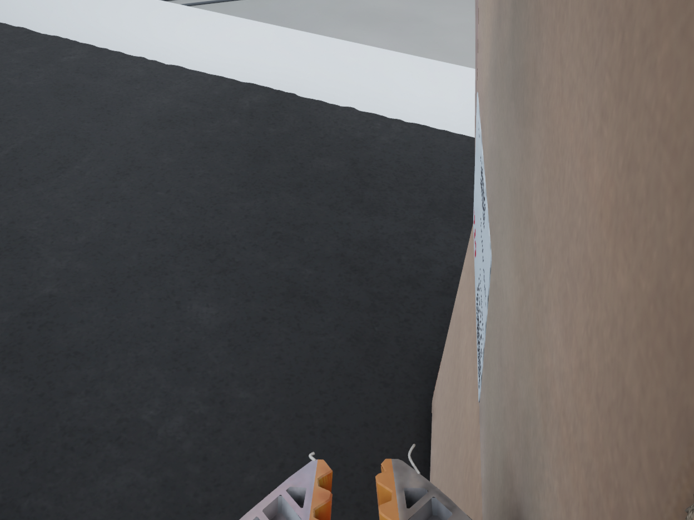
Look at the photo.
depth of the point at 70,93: 45.9 cm
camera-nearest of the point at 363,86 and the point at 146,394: The point at 146,394
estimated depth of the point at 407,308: 32.8 cm
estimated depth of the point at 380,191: 39.6 cm
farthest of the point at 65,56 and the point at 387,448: The point at 65,56
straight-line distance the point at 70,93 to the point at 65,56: 5.4 cm
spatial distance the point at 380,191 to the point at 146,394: 17.0 cm
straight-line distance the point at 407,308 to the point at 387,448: 7.5 cm
